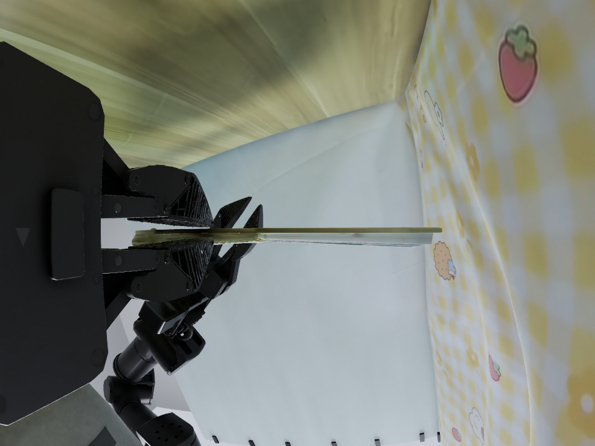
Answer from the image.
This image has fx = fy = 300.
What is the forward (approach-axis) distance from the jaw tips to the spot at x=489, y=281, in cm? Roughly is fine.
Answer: Roughly 10 centimeters.
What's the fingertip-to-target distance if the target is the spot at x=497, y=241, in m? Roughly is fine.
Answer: Roughly 0.20 meters.
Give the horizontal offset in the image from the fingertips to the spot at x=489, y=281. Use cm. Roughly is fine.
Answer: 25 centimeters to the right.
